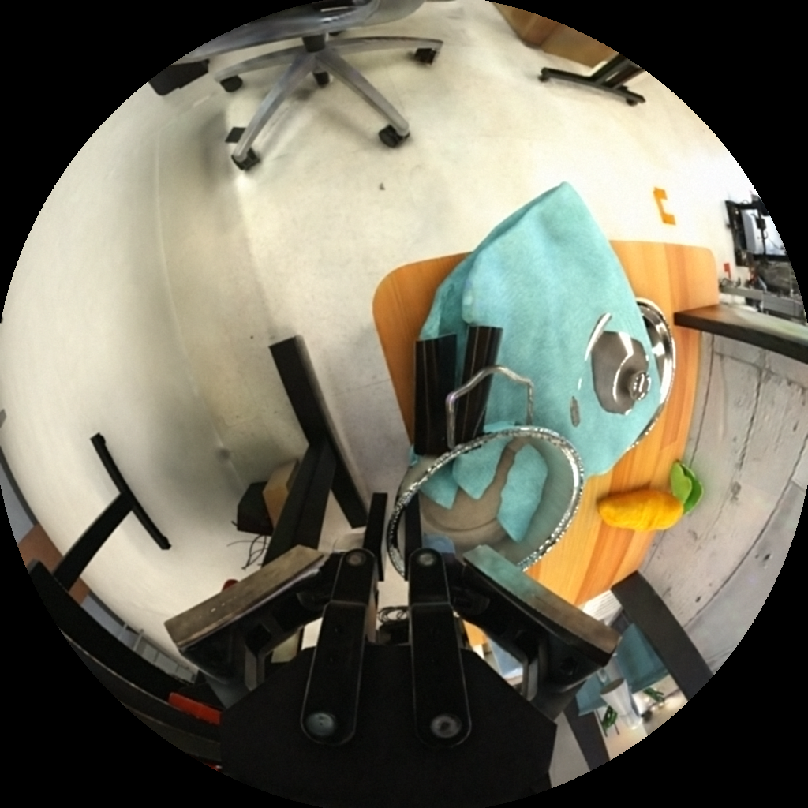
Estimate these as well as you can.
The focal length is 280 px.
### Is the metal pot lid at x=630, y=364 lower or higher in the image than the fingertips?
In the image, the metal pot lid at x=630, y=364 appears higher than the fingertips.

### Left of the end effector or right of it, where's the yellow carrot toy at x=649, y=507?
Right, that's it.

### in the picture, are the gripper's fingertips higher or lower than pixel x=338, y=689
The gripper's fingertips are higher in the picture.

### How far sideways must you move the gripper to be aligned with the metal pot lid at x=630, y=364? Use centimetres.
It's 13.1 centimetres to the right.

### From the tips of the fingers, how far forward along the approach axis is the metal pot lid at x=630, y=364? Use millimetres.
15 millimetres ahead.

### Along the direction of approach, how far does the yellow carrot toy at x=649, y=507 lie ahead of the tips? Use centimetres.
Something like 1.1 centimetres.

